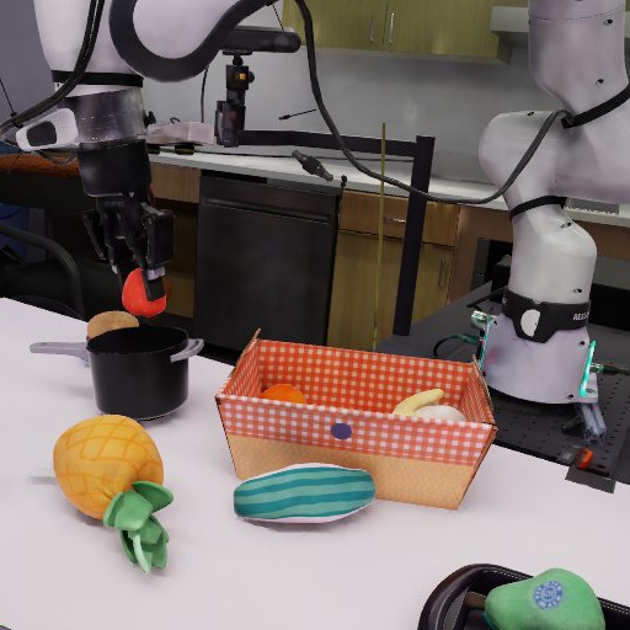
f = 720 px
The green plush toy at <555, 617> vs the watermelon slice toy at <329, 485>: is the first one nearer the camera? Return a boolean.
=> true
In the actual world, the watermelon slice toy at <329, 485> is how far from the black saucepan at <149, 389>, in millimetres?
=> The distance is about 257 mm.
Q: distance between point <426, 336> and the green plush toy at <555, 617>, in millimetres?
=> Straight line: 908 mm.
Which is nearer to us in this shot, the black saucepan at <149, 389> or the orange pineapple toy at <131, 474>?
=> It's the orange pineapple toy.
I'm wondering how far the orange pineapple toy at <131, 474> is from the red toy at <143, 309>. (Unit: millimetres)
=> roughly 246 mm
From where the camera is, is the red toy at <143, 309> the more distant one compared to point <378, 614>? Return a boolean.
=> true
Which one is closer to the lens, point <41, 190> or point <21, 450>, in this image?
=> The nearer one is point <21, 450>.
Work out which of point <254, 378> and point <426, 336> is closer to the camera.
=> Point <254, 378> is nearer.
